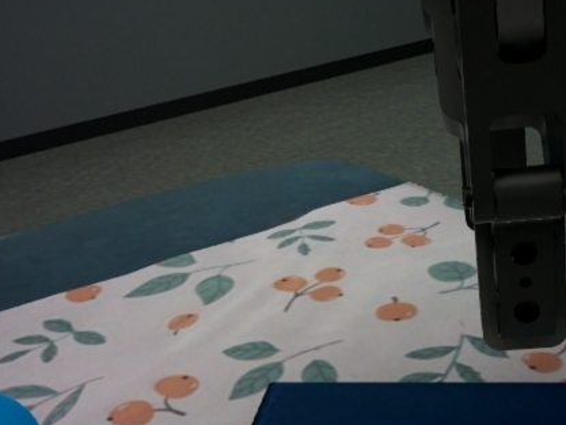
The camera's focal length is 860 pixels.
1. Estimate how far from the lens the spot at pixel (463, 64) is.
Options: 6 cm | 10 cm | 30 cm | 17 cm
17 cm
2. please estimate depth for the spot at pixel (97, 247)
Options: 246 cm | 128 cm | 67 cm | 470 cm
67 cm
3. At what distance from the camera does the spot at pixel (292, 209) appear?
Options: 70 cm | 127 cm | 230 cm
70 cm
